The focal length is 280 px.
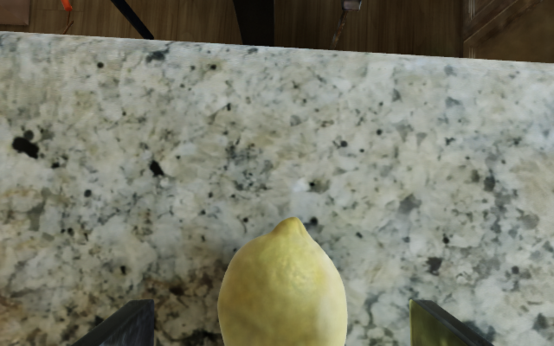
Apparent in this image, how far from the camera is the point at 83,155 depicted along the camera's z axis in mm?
161

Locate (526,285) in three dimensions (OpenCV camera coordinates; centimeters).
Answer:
(14.2, 6.4, 15.7)

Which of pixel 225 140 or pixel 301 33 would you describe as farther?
pixel 301 33

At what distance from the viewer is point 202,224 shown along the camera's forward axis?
15.9 cm

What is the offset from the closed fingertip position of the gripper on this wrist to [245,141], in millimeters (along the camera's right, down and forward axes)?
(-20, -72, 56)

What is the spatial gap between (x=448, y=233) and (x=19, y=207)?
0.247 m

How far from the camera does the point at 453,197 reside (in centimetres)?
16.0

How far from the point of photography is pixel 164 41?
17.0cm

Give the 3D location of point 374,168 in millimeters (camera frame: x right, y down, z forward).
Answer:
(57, -3, 161)

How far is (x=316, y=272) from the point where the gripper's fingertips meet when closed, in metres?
0.020

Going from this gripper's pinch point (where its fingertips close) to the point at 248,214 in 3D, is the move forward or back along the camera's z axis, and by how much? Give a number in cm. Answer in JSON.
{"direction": "forward", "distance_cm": 5.3}

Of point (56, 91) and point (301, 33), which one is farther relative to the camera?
point (301, 33)

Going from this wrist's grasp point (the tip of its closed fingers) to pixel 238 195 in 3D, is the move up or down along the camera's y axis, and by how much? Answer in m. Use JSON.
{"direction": "up", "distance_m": 0.041}

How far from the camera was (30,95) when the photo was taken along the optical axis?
0.163m

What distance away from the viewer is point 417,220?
159mm

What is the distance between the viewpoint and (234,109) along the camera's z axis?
0.163 meters

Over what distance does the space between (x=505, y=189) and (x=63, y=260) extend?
0.843 ft

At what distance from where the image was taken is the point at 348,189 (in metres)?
0.160

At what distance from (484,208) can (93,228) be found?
225 millimetres

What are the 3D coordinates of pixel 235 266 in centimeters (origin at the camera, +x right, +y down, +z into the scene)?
(-1.8, 4.1, 12.0)

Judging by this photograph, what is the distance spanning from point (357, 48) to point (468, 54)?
0.385 metres

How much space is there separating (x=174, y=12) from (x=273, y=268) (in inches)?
50.63

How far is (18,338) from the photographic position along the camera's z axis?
154mm

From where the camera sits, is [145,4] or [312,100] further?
[145,4]

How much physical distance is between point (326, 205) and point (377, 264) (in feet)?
0.144
